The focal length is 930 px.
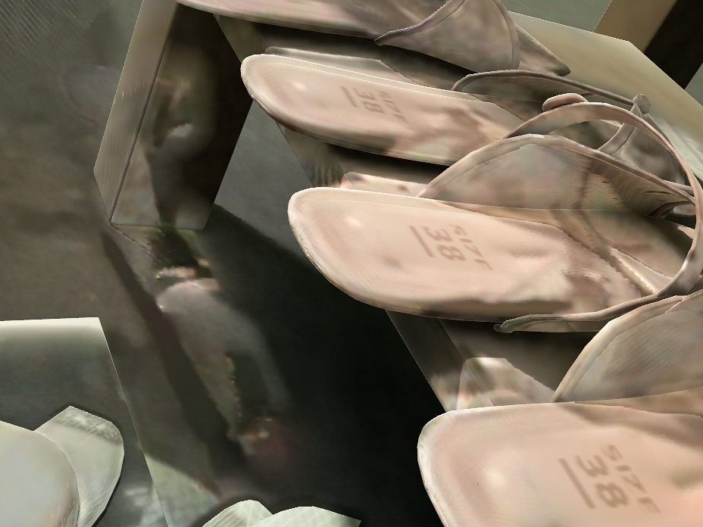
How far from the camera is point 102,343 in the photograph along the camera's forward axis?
21.30 inches

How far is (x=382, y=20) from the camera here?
49.3 cm

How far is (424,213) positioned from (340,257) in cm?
5.5

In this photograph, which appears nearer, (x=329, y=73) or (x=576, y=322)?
(x=576, y=322)

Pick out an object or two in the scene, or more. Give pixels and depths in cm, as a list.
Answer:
- pink sandal (585,250): 37.6 cm

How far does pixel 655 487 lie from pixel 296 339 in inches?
14.37

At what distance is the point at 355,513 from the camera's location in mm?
522

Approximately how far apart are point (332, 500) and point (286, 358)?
109mm

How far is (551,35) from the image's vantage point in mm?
645

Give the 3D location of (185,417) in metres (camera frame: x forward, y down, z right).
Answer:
(0.526, 0.087, -0.094)

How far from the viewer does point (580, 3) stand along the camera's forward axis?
162.0 cm

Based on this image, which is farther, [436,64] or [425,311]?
[436,64]

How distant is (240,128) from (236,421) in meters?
0.197

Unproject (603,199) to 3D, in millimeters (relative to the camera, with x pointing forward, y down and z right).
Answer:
(415, -29, 112)

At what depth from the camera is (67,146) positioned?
0.681 m

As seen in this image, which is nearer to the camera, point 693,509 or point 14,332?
point 693,509

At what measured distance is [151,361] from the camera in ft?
1.801

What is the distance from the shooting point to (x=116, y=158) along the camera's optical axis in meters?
0.622
